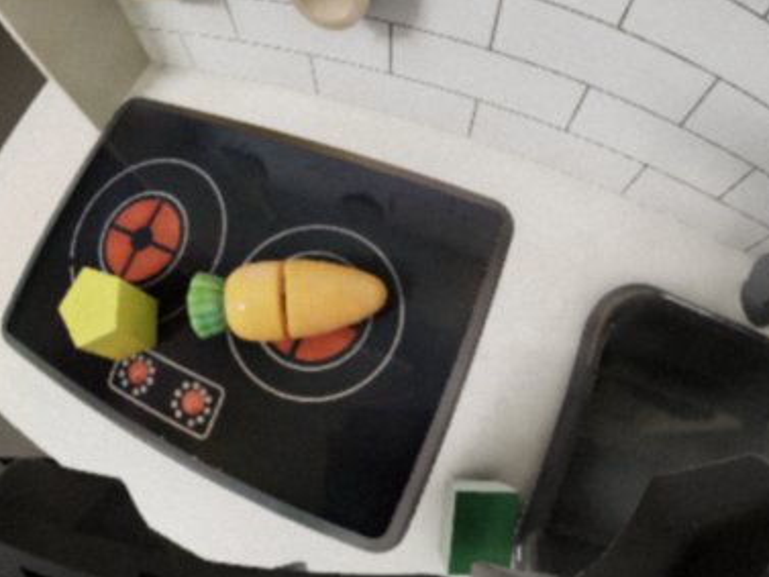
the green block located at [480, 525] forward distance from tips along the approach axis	2.9 cm
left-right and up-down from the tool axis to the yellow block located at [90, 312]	14.0 cm left, 6.8 cm up
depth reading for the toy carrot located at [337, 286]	19.9 cm
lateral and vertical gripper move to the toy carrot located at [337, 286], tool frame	2.3 cm left, 7.8 cm up
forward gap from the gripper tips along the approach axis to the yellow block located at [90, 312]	6.9 cm
